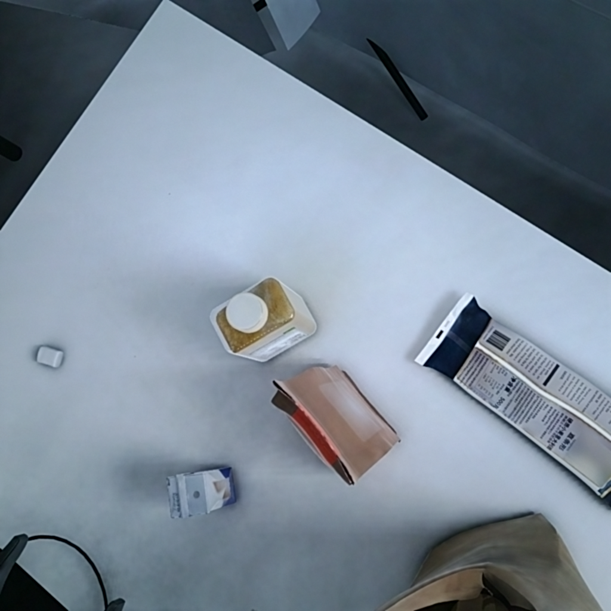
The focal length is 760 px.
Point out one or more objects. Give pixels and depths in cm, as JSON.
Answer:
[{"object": "small white cylinder", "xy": [55, 358], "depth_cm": 96.5}, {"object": "small paper pouch", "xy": [345, 432], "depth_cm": 77.4}, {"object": "food package", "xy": [555, 412], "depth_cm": 82.3}]

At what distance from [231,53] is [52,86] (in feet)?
3.563

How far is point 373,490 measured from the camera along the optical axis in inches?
34.55

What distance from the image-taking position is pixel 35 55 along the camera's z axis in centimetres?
193.3

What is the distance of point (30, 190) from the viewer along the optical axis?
102.4 cm

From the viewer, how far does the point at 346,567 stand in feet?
2.859

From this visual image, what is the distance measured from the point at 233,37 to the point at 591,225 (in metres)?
0.826

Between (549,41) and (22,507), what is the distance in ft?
3.326

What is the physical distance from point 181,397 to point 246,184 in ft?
0.916

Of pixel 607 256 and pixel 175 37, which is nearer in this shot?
pixel 175 37

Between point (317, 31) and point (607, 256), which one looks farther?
point (317, 31)

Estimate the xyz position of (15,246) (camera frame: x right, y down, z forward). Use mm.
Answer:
(-387, -79, 1016)

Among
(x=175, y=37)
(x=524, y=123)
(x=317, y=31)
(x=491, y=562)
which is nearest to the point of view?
(x=491, y=562)

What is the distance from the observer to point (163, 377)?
94.8 centimetres

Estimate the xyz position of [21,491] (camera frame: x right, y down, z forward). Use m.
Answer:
(-0.360, 0.237, 0.965)

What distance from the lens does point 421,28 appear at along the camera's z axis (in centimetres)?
141.3

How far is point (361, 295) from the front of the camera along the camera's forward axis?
91.3 cm

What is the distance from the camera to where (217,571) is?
901 mm
